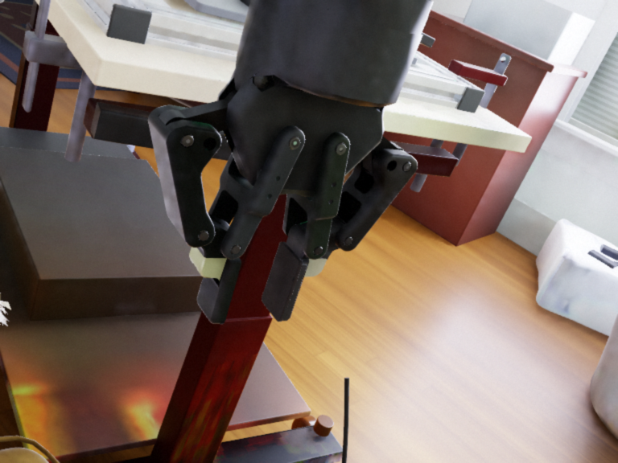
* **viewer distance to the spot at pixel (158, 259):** 1.28 metres.
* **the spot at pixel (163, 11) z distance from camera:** 0.66 metres.
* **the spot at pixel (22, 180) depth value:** 1.35 metres.
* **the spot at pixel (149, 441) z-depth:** 1.01 metres.
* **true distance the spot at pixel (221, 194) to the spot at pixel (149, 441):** 0.80 metres.
